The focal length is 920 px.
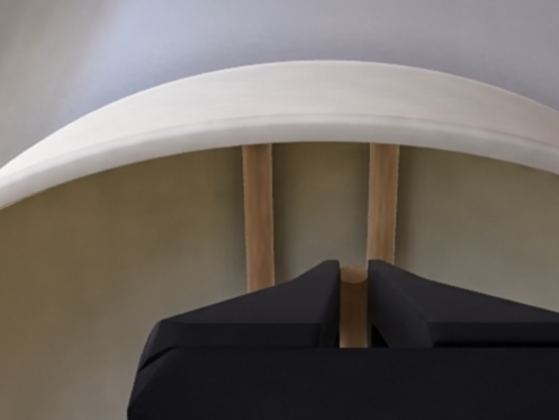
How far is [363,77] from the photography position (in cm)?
20.4

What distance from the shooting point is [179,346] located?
99 millimetres

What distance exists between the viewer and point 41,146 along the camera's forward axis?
211 millimetres

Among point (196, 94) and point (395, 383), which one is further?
point (196, 94)

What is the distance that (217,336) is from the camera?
101 mm

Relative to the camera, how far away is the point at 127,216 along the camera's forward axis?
9.39 inches

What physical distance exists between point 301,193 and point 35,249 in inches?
2.82

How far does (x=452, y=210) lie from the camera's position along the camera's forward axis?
234mm

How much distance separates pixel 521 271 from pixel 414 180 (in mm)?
41

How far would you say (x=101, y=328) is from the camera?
0.257 m

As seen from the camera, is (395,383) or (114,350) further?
(114,350)

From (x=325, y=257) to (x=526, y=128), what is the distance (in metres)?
0.078

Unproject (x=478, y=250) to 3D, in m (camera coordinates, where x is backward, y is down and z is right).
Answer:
(-0.240, 0.011, 0.052)

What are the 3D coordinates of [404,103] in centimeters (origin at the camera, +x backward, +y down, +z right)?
(-18.2, -2.1, 2.5)

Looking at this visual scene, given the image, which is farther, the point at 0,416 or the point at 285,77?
the point at 0,416

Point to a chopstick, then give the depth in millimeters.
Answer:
(263, 274), 239 millimeters

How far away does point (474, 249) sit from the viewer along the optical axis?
0.240m

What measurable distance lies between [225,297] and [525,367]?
0.161 metres
